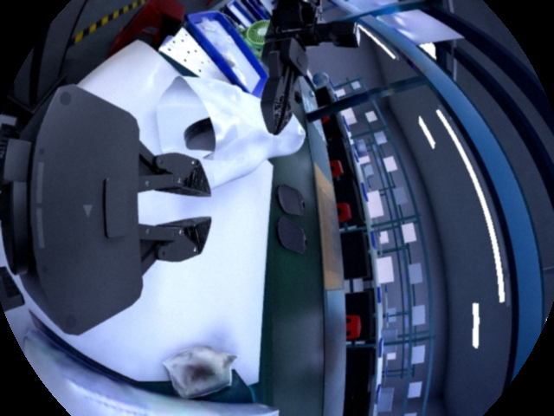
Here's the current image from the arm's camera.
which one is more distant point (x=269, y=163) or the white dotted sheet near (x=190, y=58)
Point (x=269, y=163).

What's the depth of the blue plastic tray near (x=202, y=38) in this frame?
About 35.5 cm.

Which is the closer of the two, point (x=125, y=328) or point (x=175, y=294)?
Point (x=125, y=328).

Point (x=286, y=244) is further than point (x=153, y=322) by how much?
About 34.8 cm.

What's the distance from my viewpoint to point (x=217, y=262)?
About 32.6 cm.

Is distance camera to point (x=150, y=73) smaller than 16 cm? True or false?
False.

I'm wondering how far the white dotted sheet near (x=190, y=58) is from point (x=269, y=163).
About 36.3 cm.

